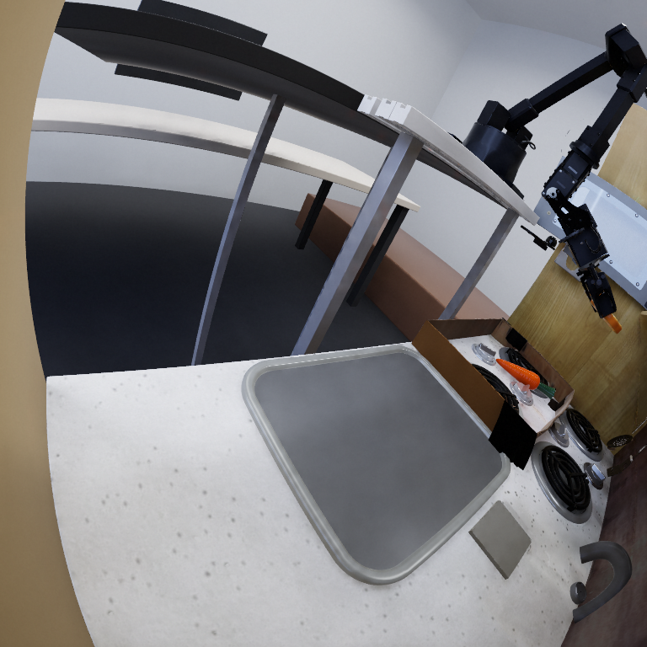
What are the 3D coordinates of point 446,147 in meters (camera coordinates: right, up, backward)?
(0.126, 0.181, -0.291)

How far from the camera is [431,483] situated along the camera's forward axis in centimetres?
25.4

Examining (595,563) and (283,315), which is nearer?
(595,563)

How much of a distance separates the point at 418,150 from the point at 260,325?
1168 mm

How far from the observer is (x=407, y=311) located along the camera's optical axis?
1.832 m

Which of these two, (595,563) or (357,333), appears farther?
(357,333)

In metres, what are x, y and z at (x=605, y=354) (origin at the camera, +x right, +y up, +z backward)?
(0.549, -0.060, -0.476)

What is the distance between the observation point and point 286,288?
5.707 ft

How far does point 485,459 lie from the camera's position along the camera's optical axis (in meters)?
0.305

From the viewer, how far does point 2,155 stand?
64mm

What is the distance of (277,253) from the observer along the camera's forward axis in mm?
2066

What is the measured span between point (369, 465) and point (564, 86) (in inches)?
22.26

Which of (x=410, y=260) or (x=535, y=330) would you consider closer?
(x=535, y=330)

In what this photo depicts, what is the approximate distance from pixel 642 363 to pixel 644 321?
80 mm

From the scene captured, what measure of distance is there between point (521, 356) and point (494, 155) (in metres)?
0.387

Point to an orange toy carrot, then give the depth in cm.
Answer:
(508,366), 49.8 cm

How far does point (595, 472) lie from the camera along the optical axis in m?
0.351

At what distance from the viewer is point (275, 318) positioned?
4.852 feet
